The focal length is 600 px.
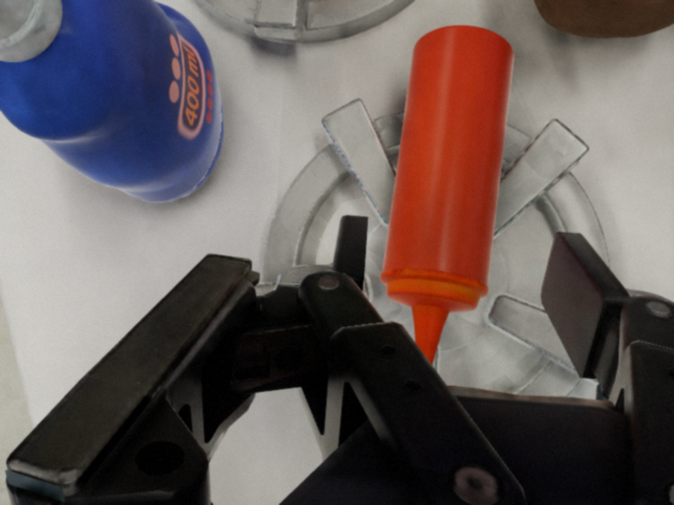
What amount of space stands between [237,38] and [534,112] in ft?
0.414

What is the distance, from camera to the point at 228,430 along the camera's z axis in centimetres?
24.5

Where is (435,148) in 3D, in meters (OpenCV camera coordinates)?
(0.031, -0.033, 0.191)

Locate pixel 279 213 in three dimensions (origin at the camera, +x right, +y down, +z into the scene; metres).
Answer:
(-0.023, -0.015, 0.237)

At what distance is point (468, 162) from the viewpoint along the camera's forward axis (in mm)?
189

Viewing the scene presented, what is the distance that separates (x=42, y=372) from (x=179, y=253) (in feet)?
0.254

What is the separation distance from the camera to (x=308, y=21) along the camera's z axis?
24.0 centimetres

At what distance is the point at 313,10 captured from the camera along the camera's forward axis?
24.0 cm

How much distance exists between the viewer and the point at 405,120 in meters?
0.207

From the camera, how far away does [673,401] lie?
0.088 m

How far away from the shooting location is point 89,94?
16.3 centimetres

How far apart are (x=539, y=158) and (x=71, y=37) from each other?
5.99 inches

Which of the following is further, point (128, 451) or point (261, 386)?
point (261, 386)

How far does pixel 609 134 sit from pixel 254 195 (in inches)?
5.61

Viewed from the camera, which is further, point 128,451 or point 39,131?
point 39,131

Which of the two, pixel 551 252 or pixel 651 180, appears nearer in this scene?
pixel 551 252

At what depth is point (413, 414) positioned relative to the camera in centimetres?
8.1
